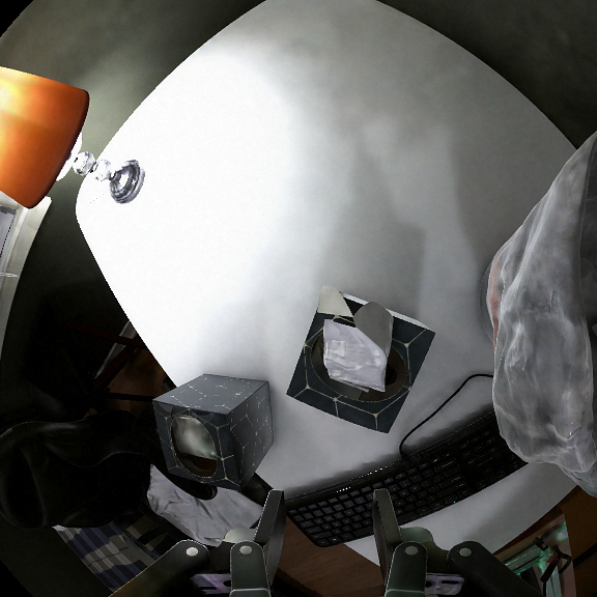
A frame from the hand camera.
(1) teleop check: sideways distance from claw to the dark tissue box located at (212, 437)? No need to be exact.
Solution: Left 5 in.
(2) teleop check: sideways distance from claw to pixel (450, 353)? No need to be exact.
Solution: Right 7 in.
(3) How would you describe where the tissue located at (345, 362) is, relative to the fingers, on all three gripper axes? No need to be exact.
Solution: Right 0 in, up 2 in and forward 5 in.
